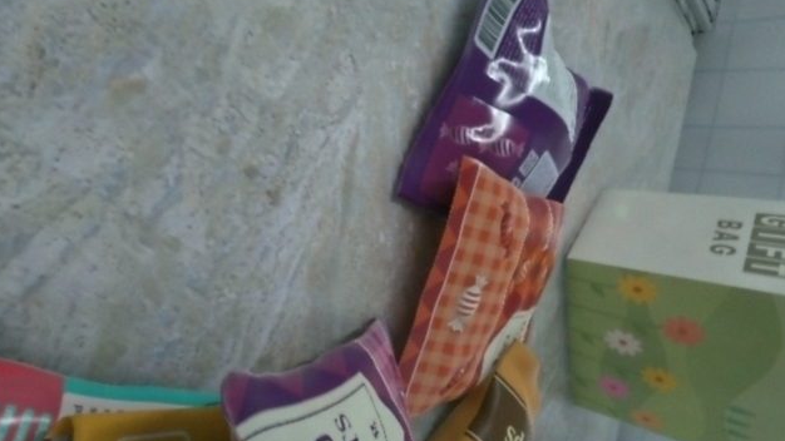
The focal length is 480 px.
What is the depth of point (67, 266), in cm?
13.0
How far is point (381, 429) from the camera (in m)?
0.155
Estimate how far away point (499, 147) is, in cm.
24.5
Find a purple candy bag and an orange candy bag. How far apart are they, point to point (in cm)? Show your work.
Purple candy bag: pixel (490, 109), depth ≈ 24.5 cm
Orange candy bag: pixel (463, 288), depth ≈ 24.3 cm
Gap across the image ≈ 9.2 cm
Depth gap = 24.5 − 24.3 = 0.2 cm
Total distance = √(gap across the image² + depth gap²) = √(9.2² + 0.2²) = 9.2 cm
